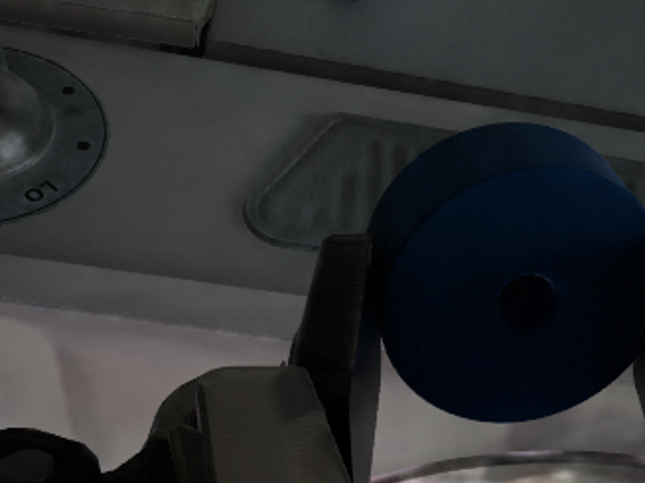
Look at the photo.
farther from camera: the point at (95,194) or the blue wheel at pixel (468,235)?

The point at (95,194)

From the camera, how far is the point at (535,458)?

260mm

Which one is closer to the lens, the point at (170,190) or the point at (547,91), in this image?

The point at (170,190)

what is distance of the point at (239,22) to the camera

304mm

How far off is the point at (101,54) from whoever took this picture?

291mm

Is the point at (38,190) out past 500mm from the camera? Return a boolean.

False

Determine the distance from the point at (95,194) to the blue wheel at pixel (468,235).

147mm

